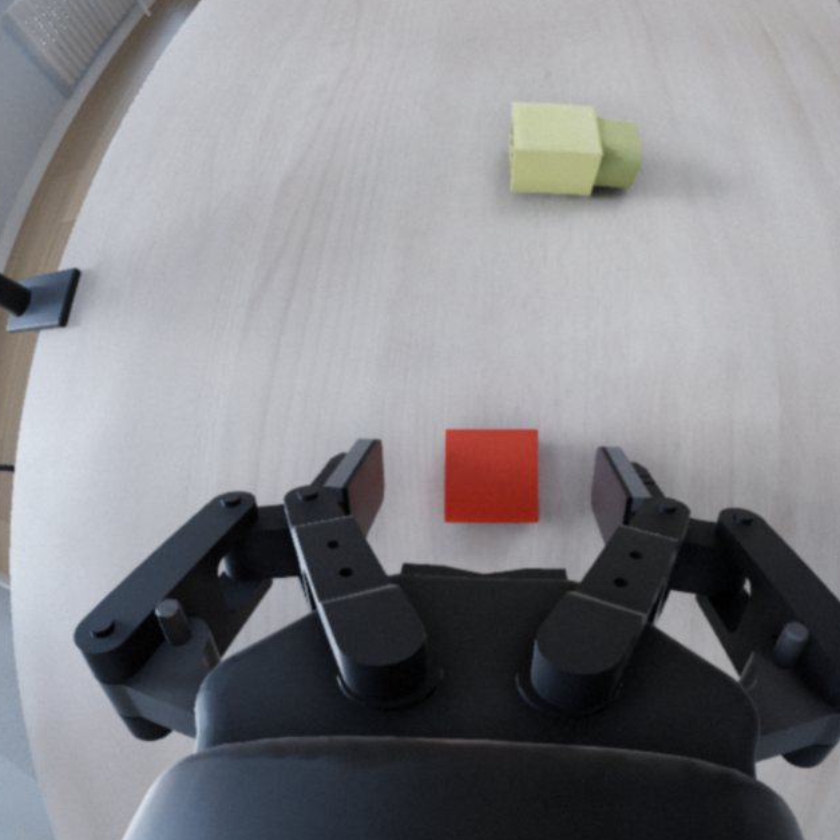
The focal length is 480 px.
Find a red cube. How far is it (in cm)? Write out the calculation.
Position in the image: (496, 464)
Edges: (444, 476), (538, 476)
Size in the image = 538 - 444 = 94 px
Physical size ≈ 3.0 cm
Depth = focal length × physical size / size in the image = 480 × 3.0 / 94 = 15.3 cm
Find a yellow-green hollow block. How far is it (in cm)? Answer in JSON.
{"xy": [581, 155], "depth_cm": 17.5}
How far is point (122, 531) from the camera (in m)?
0.180
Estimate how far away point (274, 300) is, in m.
0.197
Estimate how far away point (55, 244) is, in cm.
106.1
